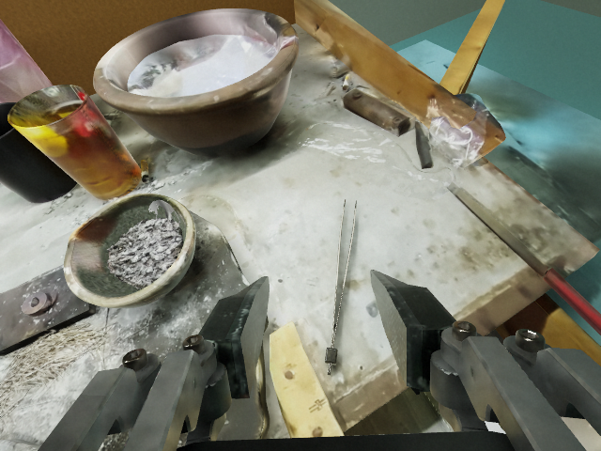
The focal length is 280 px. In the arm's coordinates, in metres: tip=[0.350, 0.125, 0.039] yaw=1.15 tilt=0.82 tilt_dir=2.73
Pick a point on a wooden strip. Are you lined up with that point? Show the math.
Wooden strip: pixel (293, 384)
Where the gripper would land if lowered vertically: (323, 337)
Error right in the picture ≈ -0.025 m
Error up in the picture ≈ -0.034 m
Picture right, in the arm's axes = (cos(yaw), sin(yaw)) = (cos(1.15), sin(1.15)) = (0.408, 0.913)
Picture up, in the arm's axes = (-sin(yaw), cos(yaw)) = (-0.913, 0.408)
Move = error right · picture right + error up · picture up = -0.025 · (0.408, 0.913) + (-0.034) · (-0.913, 0.408) = (0.021, -0.037) m
Target = tip + move = (0.350, 0.125) + (0.021, -0.037) = (0.371, 0.088) m
Length of the move = √(0.021² + (-0.037)²) = 0.043 m
Lined up (within 0.02 m)? 0.043 ≥ 0.02, so no
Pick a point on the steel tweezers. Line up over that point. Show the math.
Steel tweezers: pixel (331, 350)
Where the gripper would land if lowered vertically: (323, 337)
Error right in the picture ≈ 0.006 m
Error up in the picture ≈ -0.013 m
Picture right, in the arm's axes = (cos(yaw), sin(yaw)) = (cos(1.15), sin(1.15)) = (0.408, 0.913)
Picture up, in the arm's axes = (-sin(yaw), cos(yaw)) = (-0.913, 0.408)
Move = error right · picture right + error up · picture up = 0.006 · (0.408, 0.913) + (-0.013) · (-0.913, 0.408) = (0.014, 0.000) m
Target = tip + move = (0.350, 0.125) + (0.014, 0.000) = (0.364, 0.125) m
Length of the move = √(0.014² + 0.000²) = 0.014 m
Lined up already (within 0.02 m)? 0.014 < 0.02, so yes
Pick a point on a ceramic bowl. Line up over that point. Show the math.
Ceramic bowl: pixel (82, 263)
Where the gripper would land if lowered vertically: (323, 337)
Error right in the picture ≈ -0.182 m
Error up in the picture ≈ 0.050 m
Picture right, in the arm's axes = (cos(yaw), sin(yaw)) = (cos(1.15), sin(1.15)) = (0.408, 0.913)
Picture up, in the arm's axes = (-sin(yaw), cos(yaw)) = (-0.913, 0.408)
Move = error right · picture right + error up · picture up = -0.182 · (0.408, 0.913) + 0.050 · (-0.913, 0.408) = (-0.120, -0.146) m
Target = tip + move = (0.350, 0.125) + (-0.120, -0.146) = (0.230, -0.021) m
Length of the move = √((-0.120)² + (-0.146)²) = 0.189 m
Lined up already (within 0.02 m)? 0.189 ≥ 0.02, so no
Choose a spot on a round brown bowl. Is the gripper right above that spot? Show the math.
Round brown bowl: pixel (210, 69)
Where the gripper would land if lowered vertically: (323, 337)
Error right in the picture ≈ -0.114 m
Error up in the picture ≈ 0.309 m
Picture right, in the arm's axes = (cos(yaw), sin(yaw)) = (cos(1.15), sin(1.15)) = (0.408, 0.913)
Picture up, in the arm's axes = (-sin(yaw), cos(yaw)) = (-0.913, 0.408)
Move = error right · picture right + error up · picture up = -0.114 · (0.408, 0.913) + 0.309 · (-0.913, 0.408) = (-0.329, 0.022) m
Target = tip + move = (0.350, 0.125) + (-0.329, 0.022) = (0.021, 0.147) m
Length of the move = √((-0.329)² + 0.022²) = 0.330 m
Lined up (within 0.02 m)? 0.330 ≥ 0.02, so no
